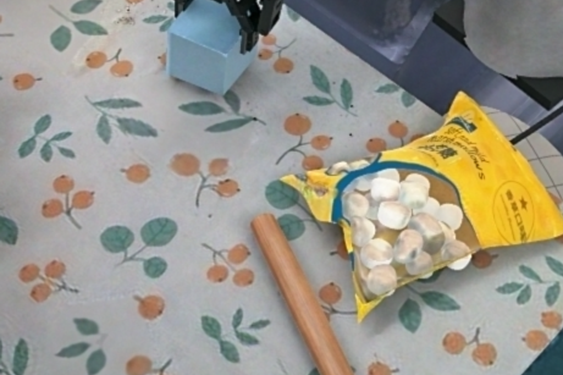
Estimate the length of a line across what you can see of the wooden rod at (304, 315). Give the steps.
Actual span ≈ 2.7 cm
Opposite edges: (294, 321), (321, 307)
Span in the image = √((321 - 294)² + (321 - 307)²) = 30 px
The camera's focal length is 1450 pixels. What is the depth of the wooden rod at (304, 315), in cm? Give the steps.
Depth = focal length · actual span / span in the image = 1450 · 2.7 / 30 = 130.5 cm
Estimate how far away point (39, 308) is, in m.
1.314
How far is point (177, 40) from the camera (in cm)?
145.4
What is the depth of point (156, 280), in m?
1.350
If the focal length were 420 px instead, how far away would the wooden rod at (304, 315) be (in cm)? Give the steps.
Depth = focal length · actual span / span in the image = 420 · 2.7 / 30 = 37.8 cm
